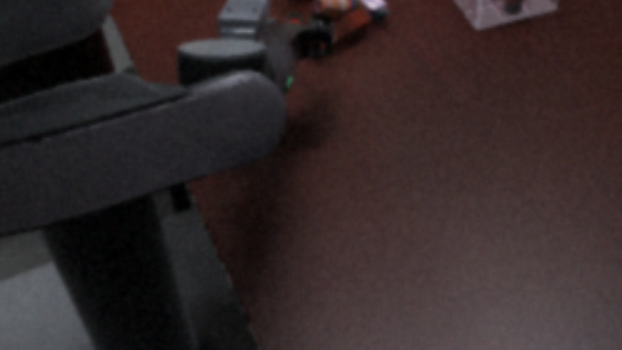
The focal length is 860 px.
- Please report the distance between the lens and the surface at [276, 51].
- I'd estimate 0.625 m.
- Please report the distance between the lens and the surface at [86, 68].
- I'd estimate 0.746 m.
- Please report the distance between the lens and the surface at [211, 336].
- I'd estimate 1.232 m.
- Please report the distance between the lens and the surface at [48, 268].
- I'd estimate 1.322 m.
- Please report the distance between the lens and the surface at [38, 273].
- I'd estimate 1.317 m.
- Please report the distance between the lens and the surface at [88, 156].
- I'd estimate 0.469 m.
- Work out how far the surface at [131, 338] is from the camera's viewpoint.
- It's about 1.042 m away.
